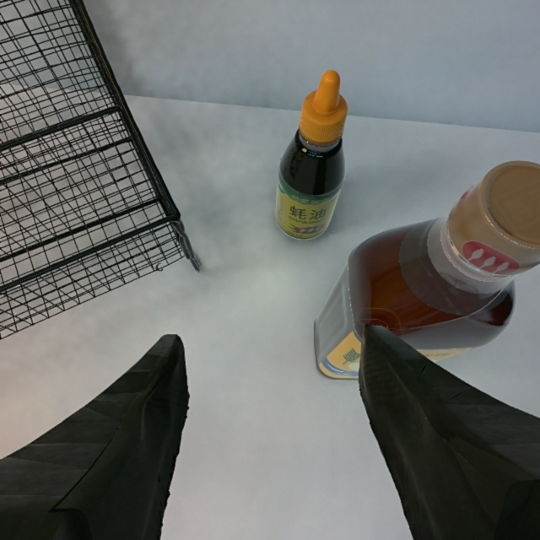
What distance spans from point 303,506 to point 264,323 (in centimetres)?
15.1

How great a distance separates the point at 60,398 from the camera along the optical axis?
35.0 cm

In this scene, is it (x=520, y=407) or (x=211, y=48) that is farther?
(x=211, y=48)

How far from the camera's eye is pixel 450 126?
0.462m

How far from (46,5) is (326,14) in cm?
25.2

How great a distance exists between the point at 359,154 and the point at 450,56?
12.0 cm

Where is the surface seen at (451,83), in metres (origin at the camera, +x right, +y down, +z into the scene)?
(0.182, -0.186, 0.413)

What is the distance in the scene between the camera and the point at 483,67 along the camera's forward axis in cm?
39.1

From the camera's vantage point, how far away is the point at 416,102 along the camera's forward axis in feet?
1.440

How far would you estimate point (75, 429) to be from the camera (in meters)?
0.071

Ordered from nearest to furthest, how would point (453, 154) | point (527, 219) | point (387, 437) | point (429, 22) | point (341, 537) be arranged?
point (387, 437)
point (527, 219)
point (341, 537)
point (429, 22)
point (453, 154)

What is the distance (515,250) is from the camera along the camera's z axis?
126 mm

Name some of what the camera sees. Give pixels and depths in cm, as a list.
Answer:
- black wire rack (110, 87): 33.3 cm
- small dark seasoning bottle (310, 207): 34.2 cm

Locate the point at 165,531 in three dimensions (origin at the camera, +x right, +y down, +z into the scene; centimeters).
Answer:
(-8.0, 20.2, 31.8)

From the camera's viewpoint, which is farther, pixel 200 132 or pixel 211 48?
pixel 200 132

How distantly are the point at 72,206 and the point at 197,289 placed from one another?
0.157 m

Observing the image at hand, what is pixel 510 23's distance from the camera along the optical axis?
0.349m

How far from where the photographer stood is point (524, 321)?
1.261 feet
